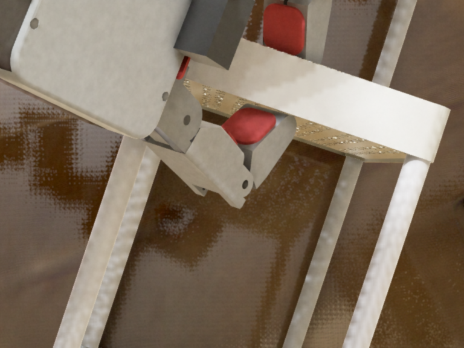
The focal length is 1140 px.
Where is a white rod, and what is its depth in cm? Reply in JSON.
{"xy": [386, 67], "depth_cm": 102.0}
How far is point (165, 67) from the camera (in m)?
0.606
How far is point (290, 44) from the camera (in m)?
0.714
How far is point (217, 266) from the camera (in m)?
1.053
